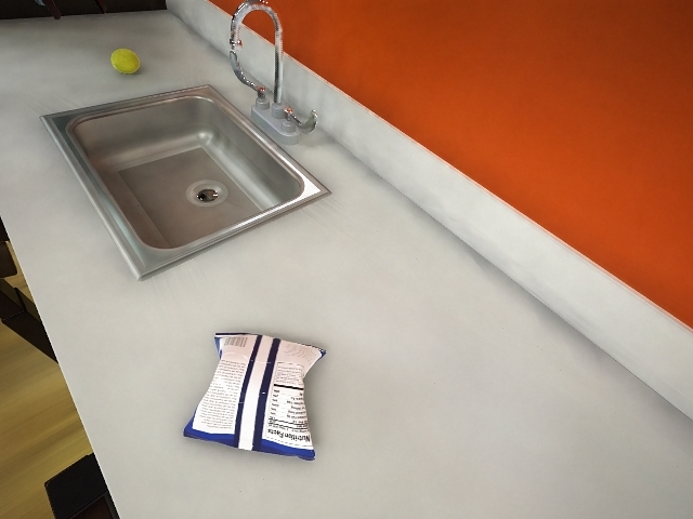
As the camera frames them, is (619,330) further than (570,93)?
Yes

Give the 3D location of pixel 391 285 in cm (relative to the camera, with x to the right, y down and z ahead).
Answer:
(6.8, 4.2, 51.8)

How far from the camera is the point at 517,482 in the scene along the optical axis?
38.3cm

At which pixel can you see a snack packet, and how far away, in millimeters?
[245,389], 319 millimeters

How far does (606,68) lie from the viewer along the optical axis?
1.273 ft

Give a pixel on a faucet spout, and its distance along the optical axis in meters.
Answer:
(238,16), 0.522 meters

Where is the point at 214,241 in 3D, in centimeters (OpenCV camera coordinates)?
(-21.0, -2.9, 49.5)

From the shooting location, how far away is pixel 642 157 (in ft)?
1.319

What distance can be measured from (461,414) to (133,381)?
0.397 meters

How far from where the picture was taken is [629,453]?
1.426 feet

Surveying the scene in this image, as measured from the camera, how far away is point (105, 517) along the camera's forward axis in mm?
312

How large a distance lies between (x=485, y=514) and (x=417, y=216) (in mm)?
451

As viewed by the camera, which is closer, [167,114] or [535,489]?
[535,489]

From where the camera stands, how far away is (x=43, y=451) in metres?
0.926

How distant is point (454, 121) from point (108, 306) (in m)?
0.579

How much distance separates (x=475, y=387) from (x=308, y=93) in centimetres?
67.8

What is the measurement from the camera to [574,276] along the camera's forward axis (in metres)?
0.507

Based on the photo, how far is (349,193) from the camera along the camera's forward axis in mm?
638

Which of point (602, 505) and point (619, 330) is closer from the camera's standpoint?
point (602, 505)
